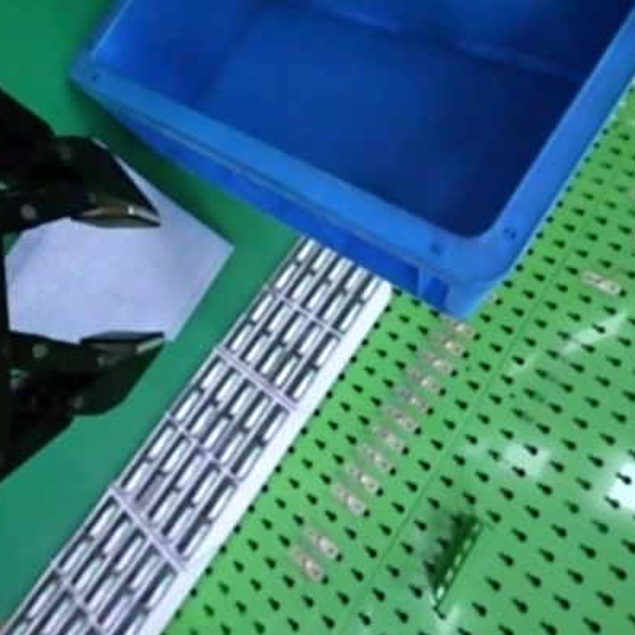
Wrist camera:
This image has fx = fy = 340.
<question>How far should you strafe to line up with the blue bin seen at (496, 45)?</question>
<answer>About 22.1 cm right, I think.</answer>
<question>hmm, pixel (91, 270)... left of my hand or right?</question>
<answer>Left, I think.</answer>
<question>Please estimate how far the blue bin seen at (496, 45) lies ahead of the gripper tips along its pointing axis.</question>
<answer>About 15.8 cm, forward only.</answer>
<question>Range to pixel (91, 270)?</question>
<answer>That's 32.9 cm.</answer>
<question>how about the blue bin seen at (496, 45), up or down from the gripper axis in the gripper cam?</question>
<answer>Up in the wrist-cam view.</answer>
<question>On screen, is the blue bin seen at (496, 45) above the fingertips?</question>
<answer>Yes.</answer>
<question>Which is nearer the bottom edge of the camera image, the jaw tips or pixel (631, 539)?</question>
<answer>Pixel (631, 539) is nearer the bottom of the camera image than the jaw tips.</answer>
